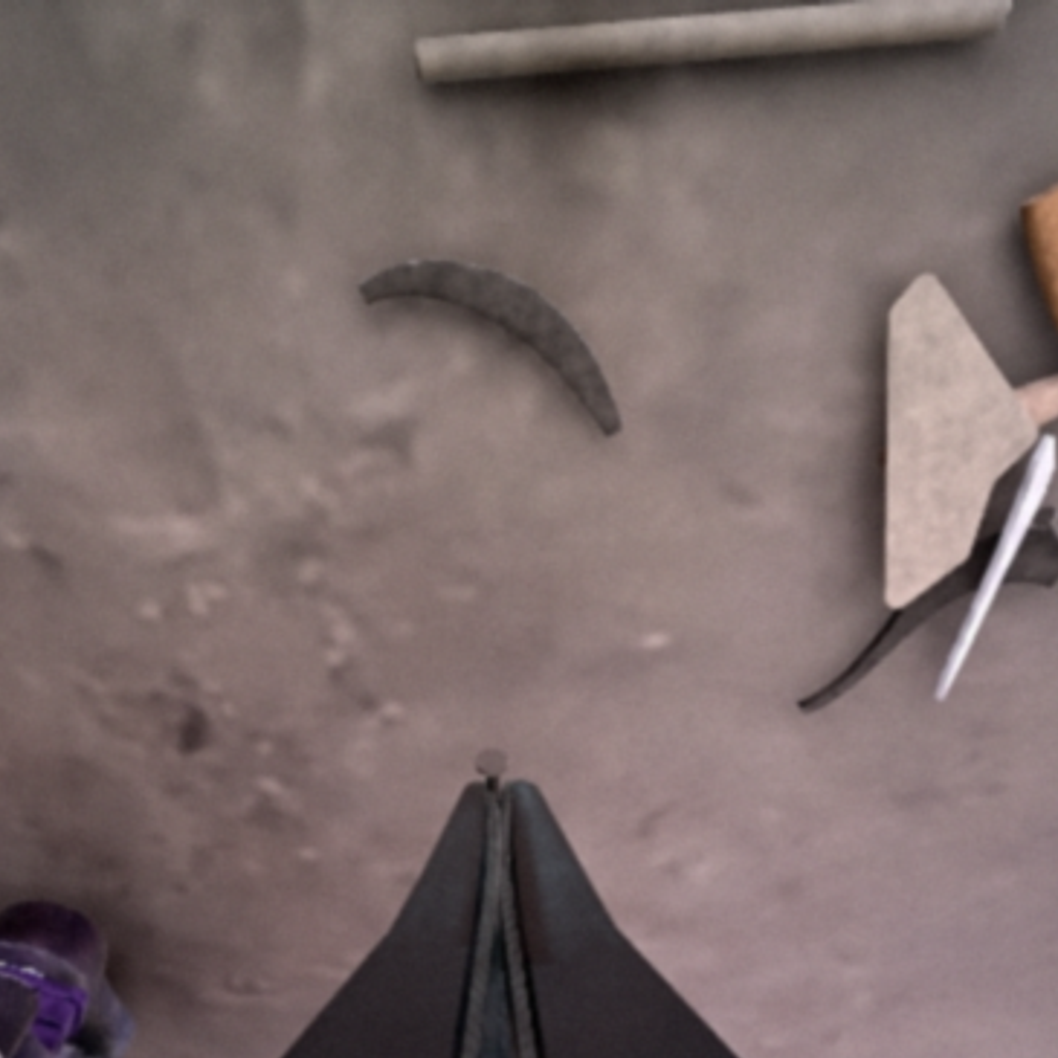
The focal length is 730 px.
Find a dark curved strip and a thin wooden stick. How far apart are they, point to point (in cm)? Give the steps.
Dark curved strip: at (450, 282), depth ≈ 11.7 cm
Thin wooden stick: at (871, 21), depth ≈ 10.0 cm
Gap in the image plane ≈ 6.5 cm
Depth gap = 11.7 − 10.0 = 1.7 cm
Straight-line distance = √(gap in the image plane² + depth gap²) = √(6.5² + 1.7²) = 6.7 cm
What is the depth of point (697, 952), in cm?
19.3
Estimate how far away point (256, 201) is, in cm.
11.5
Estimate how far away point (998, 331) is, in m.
0.124
